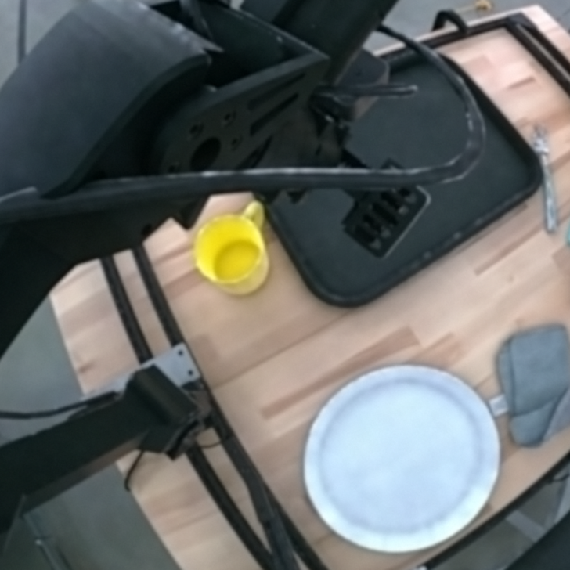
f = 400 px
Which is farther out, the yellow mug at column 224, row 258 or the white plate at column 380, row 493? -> It would be the yellow mug.
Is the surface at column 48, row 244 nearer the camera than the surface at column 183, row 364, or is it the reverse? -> Pretty sure it's the surface at column 48, row 244.
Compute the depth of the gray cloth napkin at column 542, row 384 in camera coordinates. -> 49.1 cm from the camera.
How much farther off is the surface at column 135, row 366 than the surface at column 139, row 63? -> Close to 46.5 cm.
